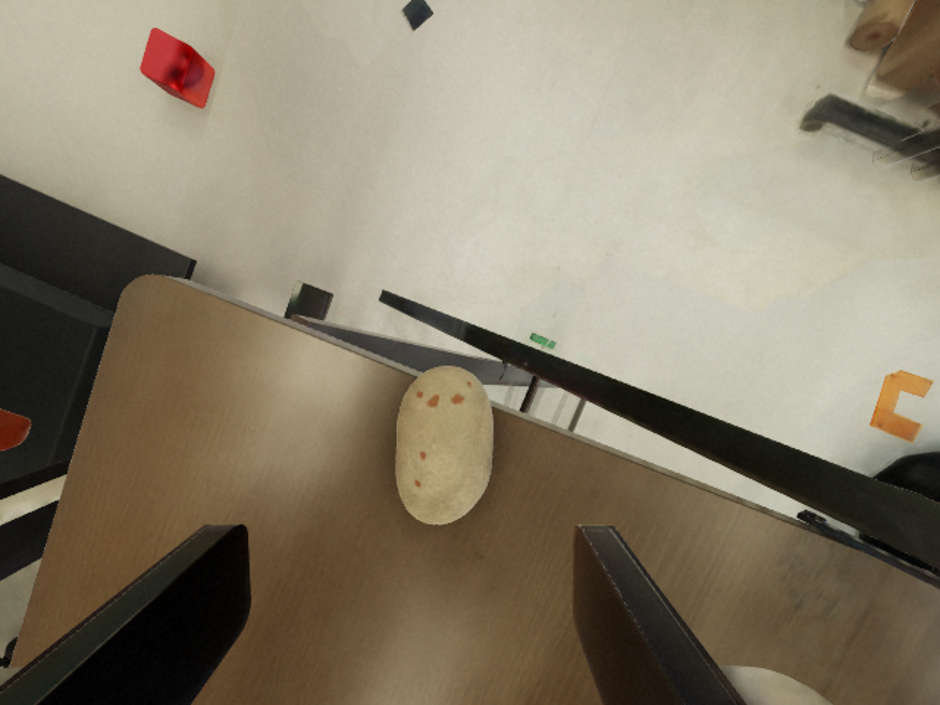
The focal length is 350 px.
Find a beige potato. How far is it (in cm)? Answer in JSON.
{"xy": [450, 450], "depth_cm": 12.6}
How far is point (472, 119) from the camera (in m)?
0.82
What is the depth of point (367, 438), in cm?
16.6
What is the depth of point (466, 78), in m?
0.81
